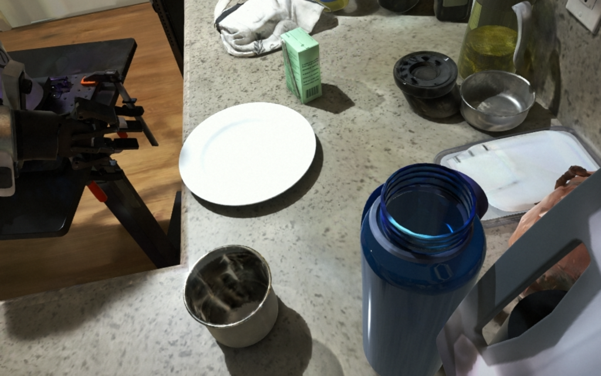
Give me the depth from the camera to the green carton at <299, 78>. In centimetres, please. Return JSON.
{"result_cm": 74.0}
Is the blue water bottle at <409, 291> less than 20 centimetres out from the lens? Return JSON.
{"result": false}
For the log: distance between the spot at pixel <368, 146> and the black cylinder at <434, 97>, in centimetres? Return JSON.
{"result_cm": 13.1}
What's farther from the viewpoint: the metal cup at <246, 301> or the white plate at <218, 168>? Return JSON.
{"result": "white plate"}
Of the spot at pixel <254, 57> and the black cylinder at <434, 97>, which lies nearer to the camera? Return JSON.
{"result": "black cylinder at <434, 97>"}
